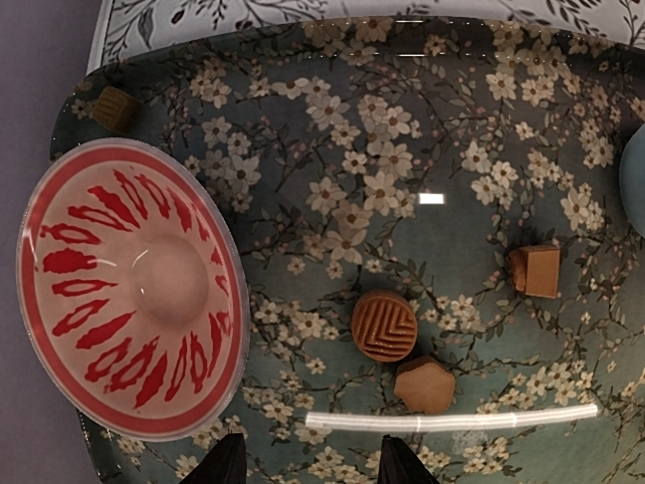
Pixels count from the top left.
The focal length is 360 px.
### Can you measure the light brown square chocolate @ <526, 263> to the spot at <35, 437> (centimetres)?
35.2

### how far away is the brown ridged chocolate @ <393, 334> from the camera in this shot
(Unit: centimetres)
14.2

### Distance, the brown ridged chocolate @ <393, 334> to the spot at <548, 447> (centimetres)?
12.9

